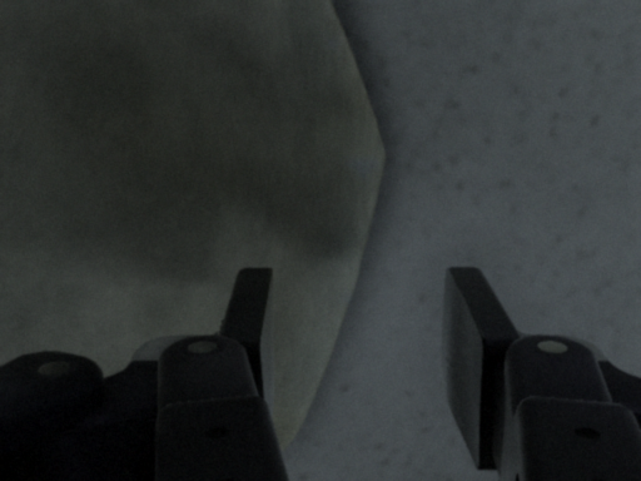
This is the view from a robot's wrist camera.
The camera sees pixel (541, 401) at a depth of 0.080 metres.
The photo places pixel (232, 31) at a depth of 0.150 metres.
Measured from the camera, the closer of pixel (547, 85) and pixel (241, 305) is pixel (241, 305).
Pixel (468, 80) sits 0.170 metres from the camera.
